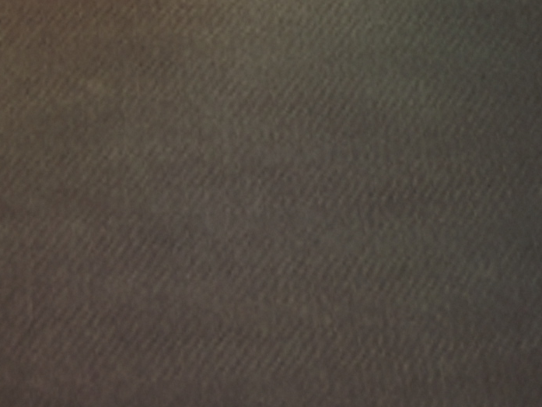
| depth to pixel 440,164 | 13.4 cm. |
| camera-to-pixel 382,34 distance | 14.0 cm. |
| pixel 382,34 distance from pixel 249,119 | 2.6 cm. |
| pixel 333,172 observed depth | 13.2 cm. |
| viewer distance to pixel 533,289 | 13.0 cm. |
